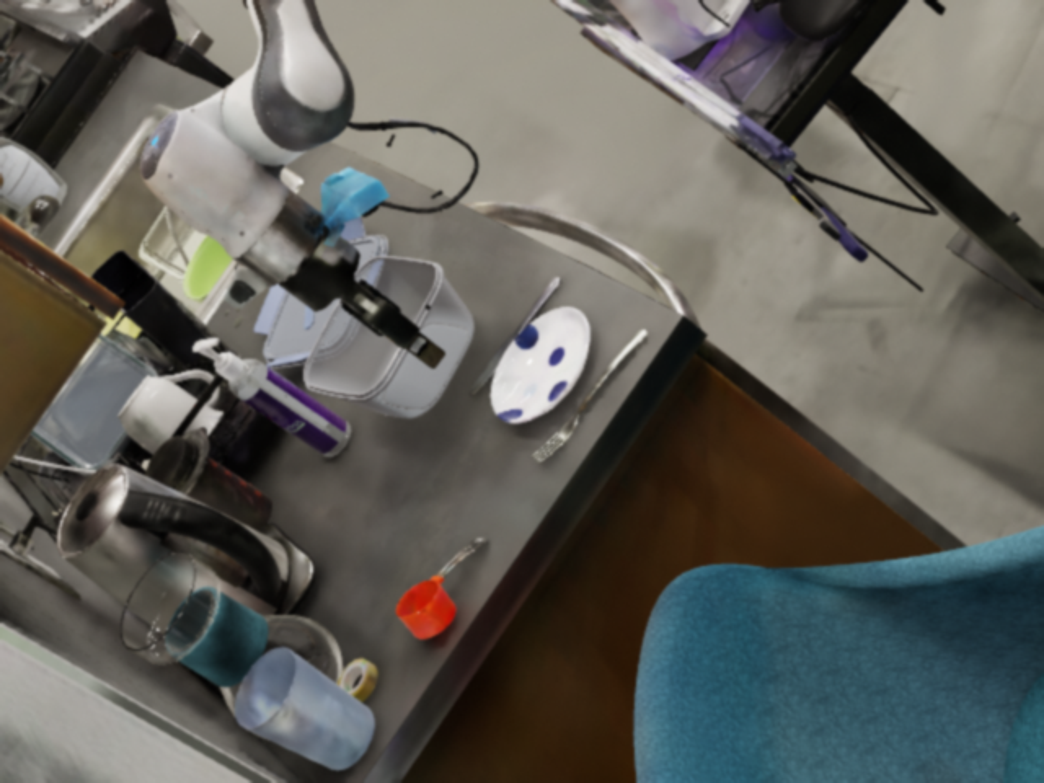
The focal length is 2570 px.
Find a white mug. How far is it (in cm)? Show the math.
Location: (159, 403)
Edge pixels: (133, 439), (184, 372)
Apparent span = sqrt((184 - 133)**2 + (439 - 372)**2) = 84 px
True span ~ 9.9 cm
Distance = focal length * true span / apparent span = 2570 * 9.9 / 84 = 302.9 cm
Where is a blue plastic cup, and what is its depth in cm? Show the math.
Location: (279, 676)
Edge pixels: (244, 677), (371, 740)
Apparent span = sqrt((371 - 244)**2 + (740 - 677)**2) = 142 px
True span ~ 14.1 cm
Distance = focal length * true span / apparent span = 2570 * 14.1 / 142 = 255.2 cm
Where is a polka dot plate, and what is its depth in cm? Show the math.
Location: (553, 345)
Edge pixels: (504, 420), (578, 310)
Apparent span = sqrt((578 - 504)**2 + (420 - 310)**2) = 133 px
True span ~ 13.8 cm
Distance = focal length * true span / apparent span = 2570 * 13.8 / 133 = 266.7 cm
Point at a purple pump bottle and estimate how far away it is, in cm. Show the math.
Location: (315, 433)
Edge pixels: (258, 412), (282, 376)
Apparent span = sqrt((282 - 258)**2 + (412 - 376)**2) = 43 px
True span ~ 4.8 cm
Distance = focal length * true span / apparent span = 2570 * 4.8 / 43 = 286.9 cm
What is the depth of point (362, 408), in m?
2.919
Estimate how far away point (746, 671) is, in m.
2.486
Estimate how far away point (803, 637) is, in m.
2.530
